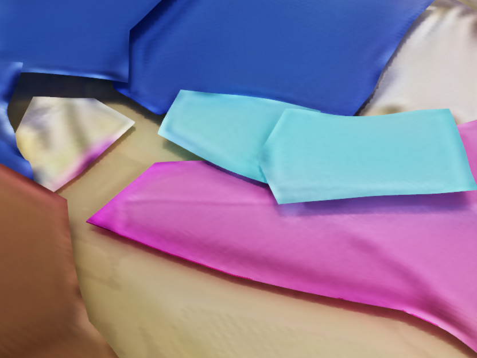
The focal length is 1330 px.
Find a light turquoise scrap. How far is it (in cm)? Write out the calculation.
Location: (418, 152)
Opposite edges: (256, 158), (463, 144)
Span in pixels = √((463 - 256)² + (158 - 144)²) = 207 px
Real span ≈ 5.2 cm
Distance = focal length × real span / span in pixels = 1330 × 5.2 / 207 = 33.4 cm
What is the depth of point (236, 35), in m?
0.39
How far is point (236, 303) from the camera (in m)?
0.29
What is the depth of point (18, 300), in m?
0.28
